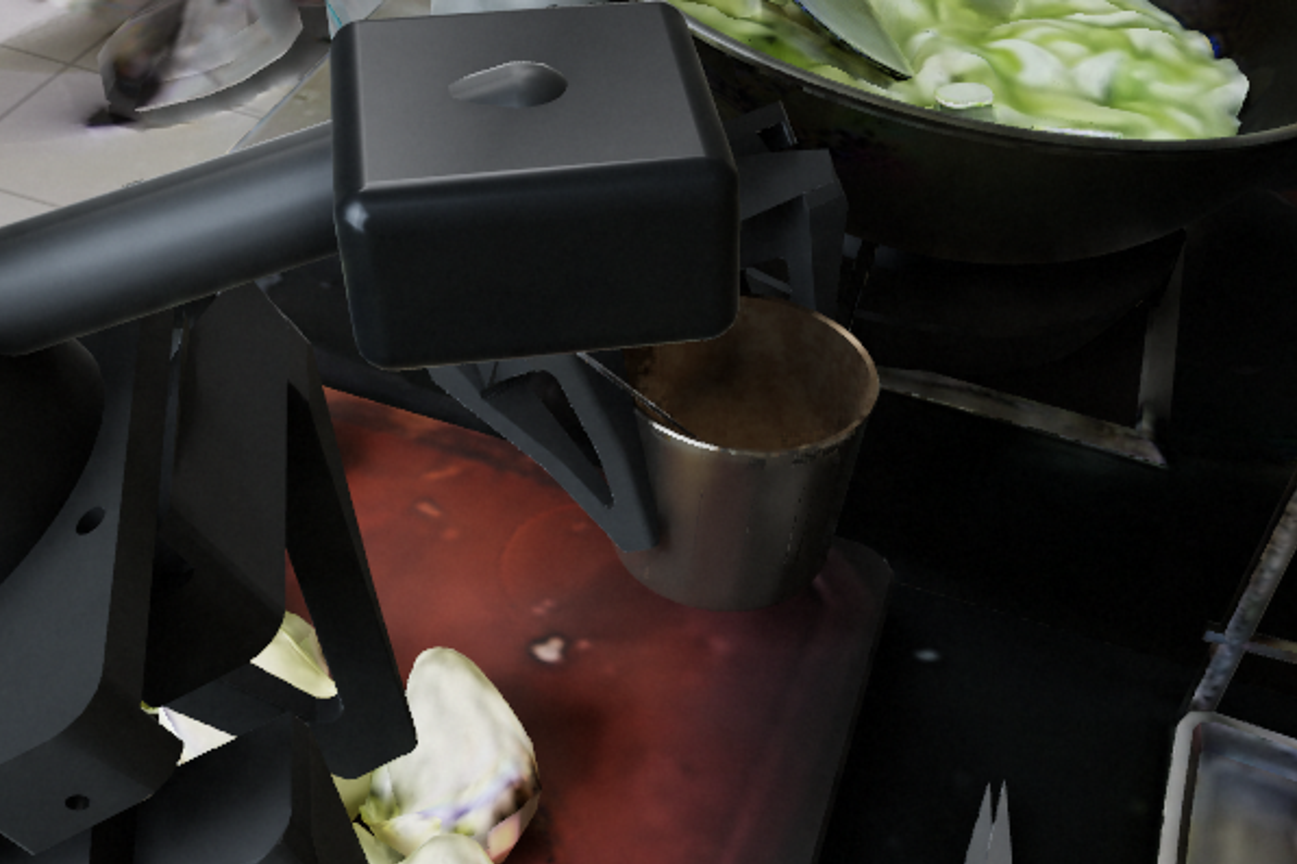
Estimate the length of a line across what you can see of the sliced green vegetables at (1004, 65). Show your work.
Actual span ≈ 7.4 cm
Opposite edges: (927, 37), (1088, 97)
Apparent span = √((1088 − 927)² + (97 − 37)²) = 172 px
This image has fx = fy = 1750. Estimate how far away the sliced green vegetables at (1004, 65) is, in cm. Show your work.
Depth = focal length × actual span ÷ apparent span = 1750 × 7.4 ÷ 172 = 75.3 cm
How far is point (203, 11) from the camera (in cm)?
220.9
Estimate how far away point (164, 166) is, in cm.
211.1
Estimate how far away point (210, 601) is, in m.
0.20
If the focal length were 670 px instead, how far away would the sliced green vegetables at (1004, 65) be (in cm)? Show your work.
Depth = focal length × actual span ÷ apparent span = 670 × 7.4 ÷ 172 = 28.8 cm
